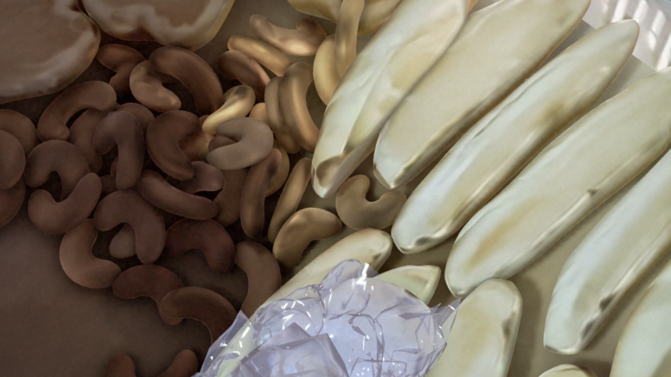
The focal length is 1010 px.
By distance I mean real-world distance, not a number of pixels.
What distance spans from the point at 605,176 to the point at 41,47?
619 mm

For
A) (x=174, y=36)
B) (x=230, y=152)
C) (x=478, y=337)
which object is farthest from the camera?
(x=174, y=36)

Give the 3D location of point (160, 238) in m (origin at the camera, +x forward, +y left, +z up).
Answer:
(1.020, 0.176, -0.051)

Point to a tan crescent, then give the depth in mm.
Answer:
(298,76), 1083 mm

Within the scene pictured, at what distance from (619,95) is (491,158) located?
15.9cm

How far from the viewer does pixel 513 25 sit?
1082 mm

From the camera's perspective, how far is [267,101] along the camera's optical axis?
3.510ft

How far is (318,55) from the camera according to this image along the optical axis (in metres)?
1.119

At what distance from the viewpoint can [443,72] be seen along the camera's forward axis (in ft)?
3.461

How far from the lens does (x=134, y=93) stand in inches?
43.17

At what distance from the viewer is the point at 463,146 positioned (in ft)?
3.358

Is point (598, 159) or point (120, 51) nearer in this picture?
point (598, 159)

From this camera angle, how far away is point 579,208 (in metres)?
0.996

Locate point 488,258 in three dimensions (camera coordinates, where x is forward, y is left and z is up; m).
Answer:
(0.971, -0.147, -0.067)

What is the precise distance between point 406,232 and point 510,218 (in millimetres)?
102

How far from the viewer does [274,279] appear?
998mm

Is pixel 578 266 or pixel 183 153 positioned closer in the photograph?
pixel 578 266

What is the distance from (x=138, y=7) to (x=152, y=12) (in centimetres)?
1.8
